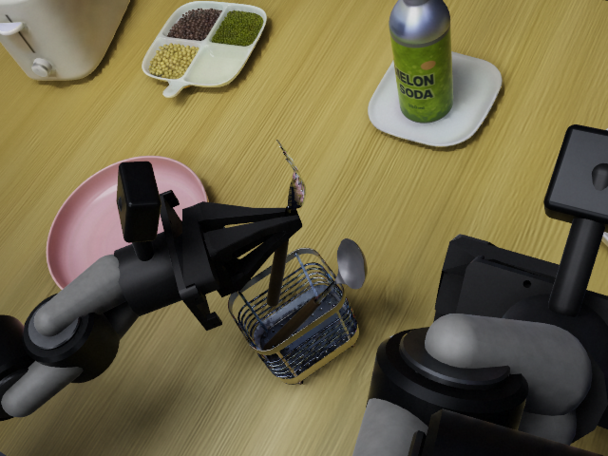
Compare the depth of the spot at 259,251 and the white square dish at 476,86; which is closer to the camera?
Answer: The spot at 259,251
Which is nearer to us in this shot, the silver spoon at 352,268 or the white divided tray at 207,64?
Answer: The silver spoon
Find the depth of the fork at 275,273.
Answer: Roughly 0.585 m
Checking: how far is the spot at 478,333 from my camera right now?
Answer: Roughly 0.246 m
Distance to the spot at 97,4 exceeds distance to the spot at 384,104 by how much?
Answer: Roughly 0.144 m
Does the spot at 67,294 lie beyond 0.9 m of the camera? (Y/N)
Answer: N
